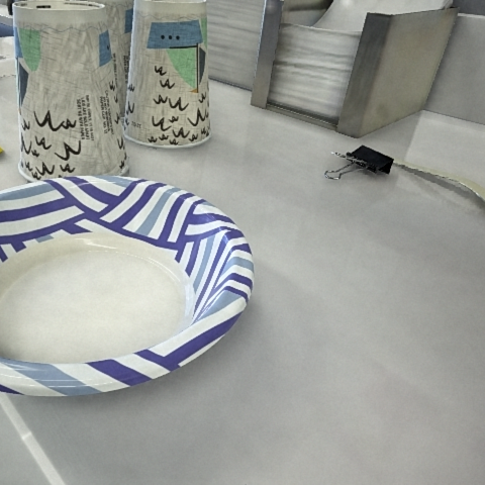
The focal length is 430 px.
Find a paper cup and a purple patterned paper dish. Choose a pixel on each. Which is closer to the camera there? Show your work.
Paper cup: pixel (161, 89), depth ~ 35.9 cm
Purple patterned paper dish: pixel (17, 275), depth ~ 22.5 cm
Comparison: 22.5 < 35.9
Closer to the camera: purple patterned paper dish
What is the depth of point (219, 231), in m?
0.21
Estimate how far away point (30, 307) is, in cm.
20.5
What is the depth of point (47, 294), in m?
0.21
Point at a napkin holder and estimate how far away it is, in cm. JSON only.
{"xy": [398, 54], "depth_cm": 40.2}
